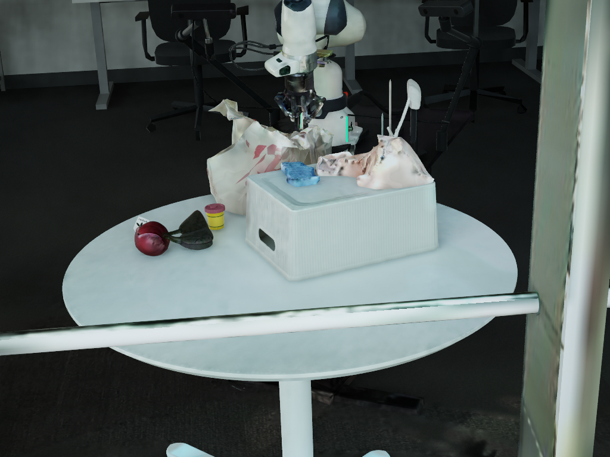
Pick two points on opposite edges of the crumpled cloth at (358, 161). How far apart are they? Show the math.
Physical size ≈ 25.0 cm
Edges: (317, 161), (421, 161)
Size in pixels = 421 - 317 = 104 px
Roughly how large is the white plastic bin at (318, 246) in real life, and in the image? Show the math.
Physical size ≈ 43.9 cm
Edges: (246, 224), (437, 228)
Size in pixels = sqrt((437 - 246)^2 + (228 - 224)^2) = 191 px
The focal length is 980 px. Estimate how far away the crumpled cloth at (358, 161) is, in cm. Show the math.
Distance = focal length * physical size / size in pixels = 980 * 25.0 / 104 = 235.6 cm
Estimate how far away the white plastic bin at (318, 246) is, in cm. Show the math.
Distance = focal length * physical size / size in pixels = 980 * 43.9 / 191 = 225.2 cm
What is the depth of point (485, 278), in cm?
208.1
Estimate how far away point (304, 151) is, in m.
2.51
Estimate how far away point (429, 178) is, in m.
2.17
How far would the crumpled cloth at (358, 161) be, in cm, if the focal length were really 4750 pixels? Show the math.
Distance = focal length * physical size / size in pixels = 4750 * 25.0 / 104 = 1141.8 cm
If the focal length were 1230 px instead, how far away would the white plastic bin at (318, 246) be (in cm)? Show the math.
Distance = focal length * physical size / size in pixels = 1230 * 43.9 / 191 = 282.7 cm
